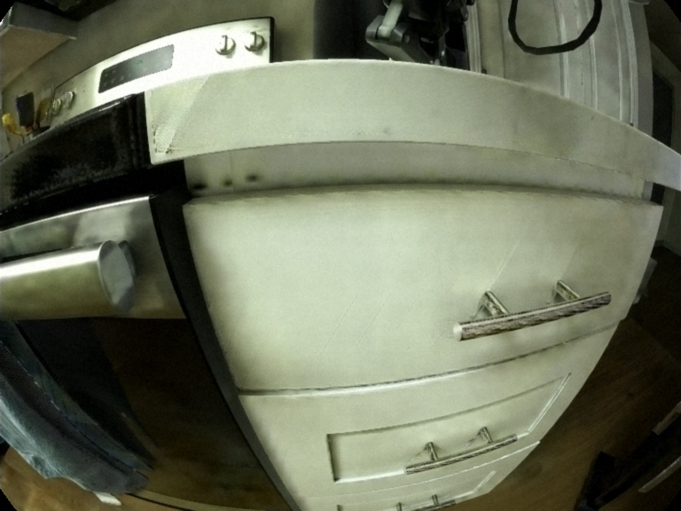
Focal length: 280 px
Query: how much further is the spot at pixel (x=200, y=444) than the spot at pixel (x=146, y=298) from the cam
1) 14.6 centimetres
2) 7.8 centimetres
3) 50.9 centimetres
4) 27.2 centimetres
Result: 2
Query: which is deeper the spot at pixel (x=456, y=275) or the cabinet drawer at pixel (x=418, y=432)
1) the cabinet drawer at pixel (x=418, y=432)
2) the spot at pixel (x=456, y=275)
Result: 1
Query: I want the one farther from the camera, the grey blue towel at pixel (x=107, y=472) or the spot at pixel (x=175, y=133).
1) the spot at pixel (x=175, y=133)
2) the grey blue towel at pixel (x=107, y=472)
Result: 2
